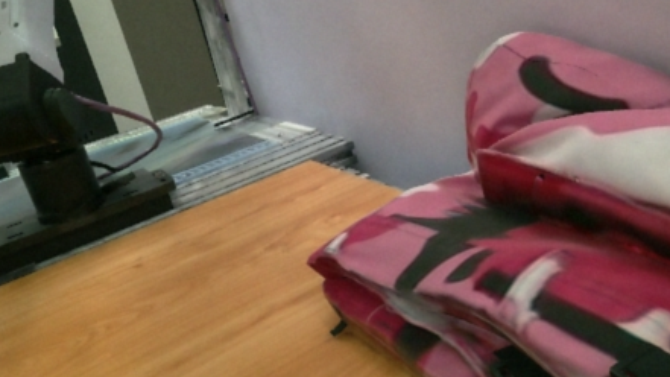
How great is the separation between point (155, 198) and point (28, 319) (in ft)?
0.584

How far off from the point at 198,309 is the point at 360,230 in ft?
0.451

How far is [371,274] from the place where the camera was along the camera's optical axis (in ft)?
0.865

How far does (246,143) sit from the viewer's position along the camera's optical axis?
72.8 centimetres

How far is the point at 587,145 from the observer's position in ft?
0.799

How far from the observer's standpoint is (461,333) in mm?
245

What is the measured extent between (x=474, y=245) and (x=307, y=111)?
489mm

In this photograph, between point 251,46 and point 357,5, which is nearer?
point 357,5

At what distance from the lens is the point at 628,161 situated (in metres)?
0.226

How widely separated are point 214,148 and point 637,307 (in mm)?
619

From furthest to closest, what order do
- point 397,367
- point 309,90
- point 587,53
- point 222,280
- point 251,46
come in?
point 251,46 → point 309,90 → point 222,280 → point 587,53 → point 397,367

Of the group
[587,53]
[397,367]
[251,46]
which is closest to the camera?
[397,367]

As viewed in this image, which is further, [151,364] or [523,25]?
[523,25]

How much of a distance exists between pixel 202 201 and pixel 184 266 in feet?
0.471

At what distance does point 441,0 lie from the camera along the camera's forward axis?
1.359ft

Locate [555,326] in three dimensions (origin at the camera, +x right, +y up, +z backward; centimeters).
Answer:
(8.2, -5.1, -20.3)

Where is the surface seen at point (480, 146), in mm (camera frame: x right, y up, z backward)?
(92, 27, -338)

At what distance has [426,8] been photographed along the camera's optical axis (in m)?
0.433

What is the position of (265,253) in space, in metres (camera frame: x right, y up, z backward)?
(-0.054, -0.050, -0.414)

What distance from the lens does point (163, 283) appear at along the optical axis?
40.6 centimetres

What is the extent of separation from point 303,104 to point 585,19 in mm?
450

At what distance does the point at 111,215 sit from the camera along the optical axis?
1.740 ft
